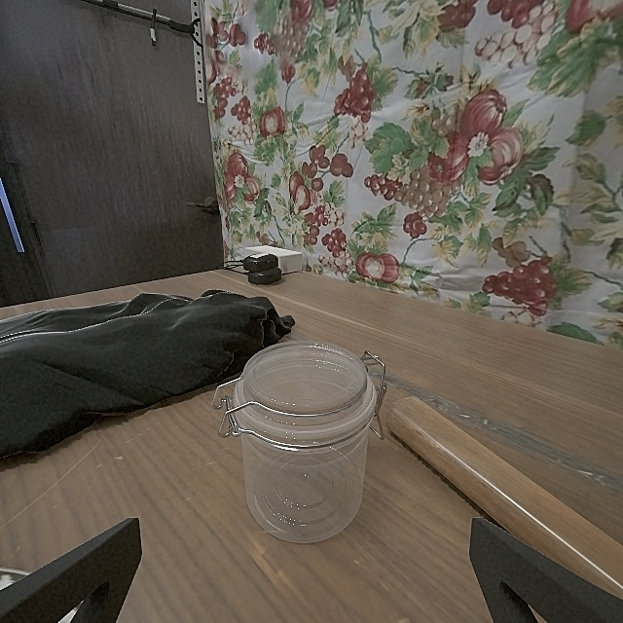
Query: Give an estimate of the distance between point (350,576) and the clear container at (305,434). Measure in mm.
Result: 83 millimeters
Query: Give an estimate of the distance between the black adapter at (266,260) and point (398,71). Measure in mm.
Result: 383 millimeters
Query: Give an estimate of the distance between point (355,308) and point (563,218). Measure in mm.
Result: 298 millimeters
Query: Give an estimate of the distance between point (33,365) and point (125,201). Measure in mm.
Result: 1663 millimeters
Query: closer one? the black adapter at (266,260) / the clear container at (305,434)
Result: the clear container
Query: At what distance from the camera does point (355,308) appear, in mm?
Result: 518 millimeters
Query: what depth is point (563,218) at
Measure in mm.
Result: 395 millimeters
Query: Which has the lower depth value, point (125,201) or point (398,71)?
Result: point (398,71)
